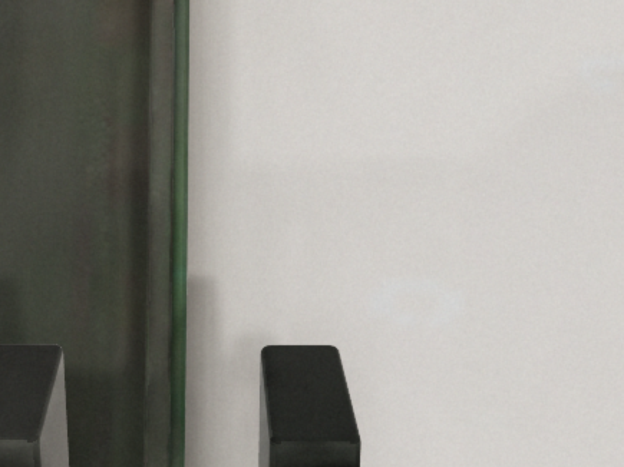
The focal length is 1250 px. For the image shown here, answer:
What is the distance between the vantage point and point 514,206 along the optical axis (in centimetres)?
17.2

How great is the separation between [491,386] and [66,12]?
0.08 meters

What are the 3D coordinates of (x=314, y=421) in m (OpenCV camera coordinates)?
(0.000, 0.016, 0.108)

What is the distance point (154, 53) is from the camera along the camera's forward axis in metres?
0.15

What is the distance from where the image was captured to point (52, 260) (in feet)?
0.54

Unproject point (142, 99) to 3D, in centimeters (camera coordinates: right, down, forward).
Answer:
(-2.3, -1.8, 16.7)

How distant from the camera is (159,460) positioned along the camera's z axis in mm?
149

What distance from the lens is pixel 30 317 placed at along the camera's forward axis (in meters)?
0.16

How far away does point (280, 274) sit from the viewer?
169mm

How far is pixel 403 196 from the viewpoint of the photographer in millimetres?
171

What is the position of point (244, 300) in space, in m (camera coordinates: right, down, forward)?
(-0.009, 0.009, 0.168)

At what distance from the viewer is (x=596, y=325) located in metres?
0.17

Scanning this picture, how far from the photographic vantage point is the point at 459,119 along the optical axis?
17.3 centimetres
